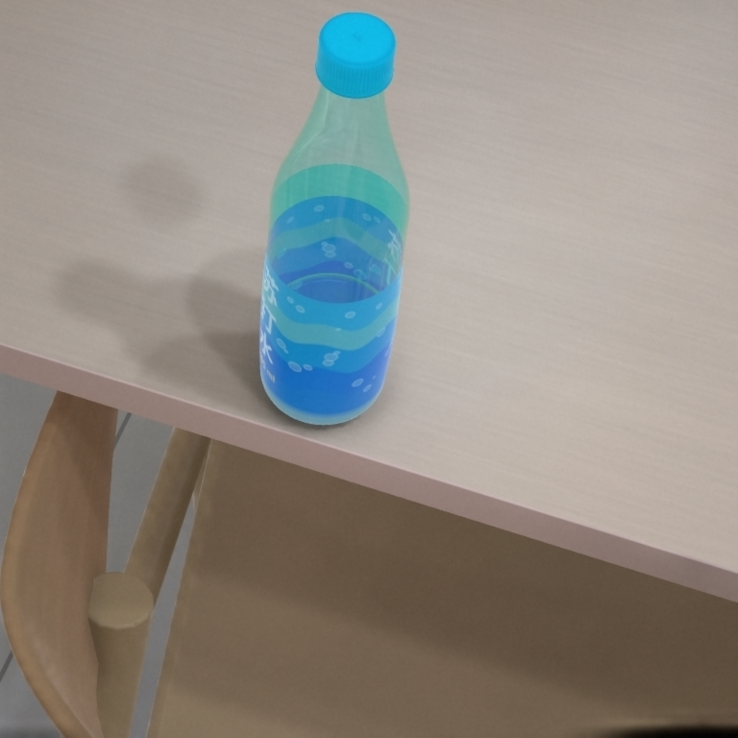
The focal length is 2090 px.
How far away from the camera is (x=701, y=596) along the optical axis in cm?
127.7

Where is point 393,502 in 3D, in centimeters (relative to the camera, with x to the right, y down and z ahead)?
(1.5, 8.3, 130.6)

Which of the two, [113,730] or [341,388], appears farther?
[113,730]

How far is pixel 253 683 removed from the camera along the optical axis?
1.227m

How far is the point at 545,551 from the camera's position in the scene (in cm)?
129.0

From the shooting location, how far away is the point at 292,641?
4.085ft

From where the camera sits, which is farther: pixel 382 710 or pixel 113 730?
pixel 382 710

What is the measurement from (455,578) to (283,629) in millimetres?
111

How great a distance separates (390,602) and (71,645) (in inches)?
11.50

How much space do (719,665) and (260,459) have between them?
31.1 cm

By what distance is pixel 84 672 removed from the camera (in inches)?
40.89

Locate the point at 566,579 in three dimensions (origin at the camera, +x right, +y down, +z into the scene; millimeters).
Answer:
(121, 129, 1279)

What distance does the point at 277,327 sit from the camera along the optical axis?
0.906 metres

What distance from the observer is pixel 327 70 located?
790 millimetres

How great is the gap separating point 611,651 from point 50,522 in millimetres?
402

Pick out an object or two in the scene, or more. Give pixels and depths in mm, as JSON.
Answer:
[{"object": "water bottle", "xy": [318, 304], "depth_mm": 878}]

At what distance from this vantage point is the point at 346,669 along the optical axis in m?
1.236

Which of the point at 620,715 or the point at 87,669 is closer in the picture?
the point at 87,669
